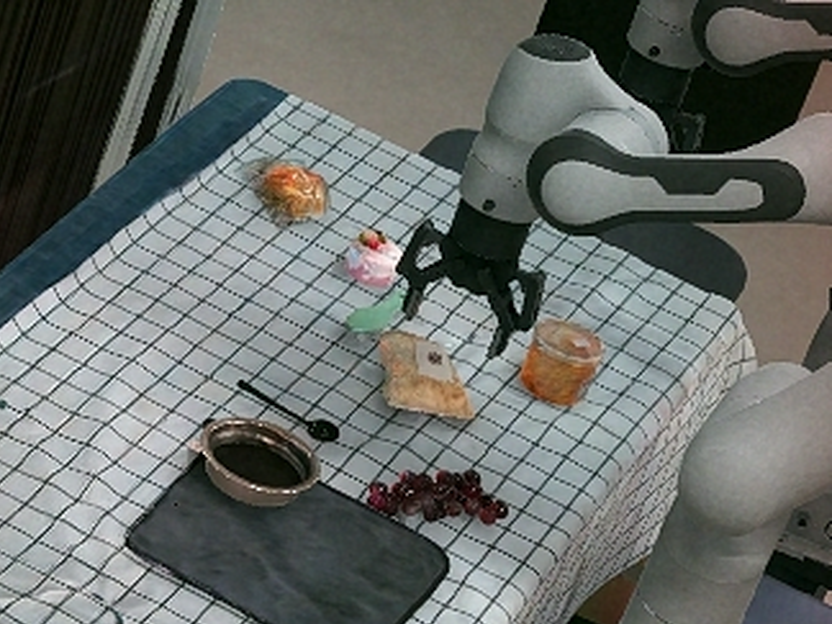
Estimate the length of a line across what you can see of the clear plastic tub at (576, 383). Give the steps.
Physical size ≈ 7.9 cm
Opposite edges: (524, 364), (587, 389)
Size in pixels = √((587 − 524)² + (389 − 364)²) = 68 px
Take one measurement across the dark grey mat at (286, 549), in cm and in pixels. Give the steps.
Physical size ≈ 29.5 cm
Opposite edges: (169, 485), (410, 617)
Size in pixels = √((410 − 169)² + (617 − 485)²) = 275 px
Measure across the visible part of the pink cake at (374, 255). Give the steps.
Physical size ≈ 6.6 cm
Opposite edges: (368, 284), (380, 231)
Size in pixels = √((380 − 368)² + (284 − 231)²) = 54 px
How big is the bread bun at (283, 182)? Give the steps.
Physical size ≈ 10.0 cm
Opposite edges: (264, 156), (312, 220)
Size in pixels = √((312 − 264)² + (220 − 156)²) = 80 px
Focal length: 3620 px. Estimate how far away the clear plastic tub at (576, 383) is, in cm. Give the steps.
Distance from the camera = focal length × physical size / size in pixels = 3620 × 7.9 / 68 = 420.6 cm
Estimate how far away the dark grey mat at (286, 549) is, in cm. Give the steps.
Distance from the camera = focal length × physical size / size in pixels = 3620 × 29.5 / 275 = 388.3 cm
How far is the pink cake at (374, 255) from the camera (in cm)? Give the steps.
Distance from the camera = focal length × physical size / size in pixels = 3620 × 6.6 / 54 = 442.4 cm
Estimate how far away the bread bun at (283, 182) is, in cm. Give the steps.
Distance from the camera = focal length × physical size / size in pixels = 3620 × 10.0 / 80 = 452.5 cm
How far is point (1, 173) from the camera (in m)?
4.744
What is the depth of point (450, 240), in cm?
358.8
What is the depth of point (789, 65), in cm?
511.5
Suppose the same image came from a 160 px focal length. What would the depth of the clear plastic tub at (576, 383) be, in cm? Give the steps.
Distance from the camera = focal length × physical size / size in pixels = 160 × 7.9 / 68 = 18.6 cm
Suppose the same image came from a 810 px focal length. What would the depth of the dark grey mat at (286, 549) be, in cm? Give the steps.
Distance from the camera = focal length × physical size / size in pixels = 810 × 29.5 / 275 = 86.9 cm
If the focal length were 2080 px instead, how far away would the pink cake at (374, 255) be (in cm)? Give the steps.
Distance from the camera = focal length × physical size / size in pixels = 2080 × 6.6 / 54 = 254.2 cm
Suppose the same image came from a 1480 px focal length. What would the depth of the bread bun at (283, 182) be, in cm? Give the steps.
Distance from the camera = focal length × physical size / size in pixels = 1480 × 10.0 / 80 = 185.0 cm
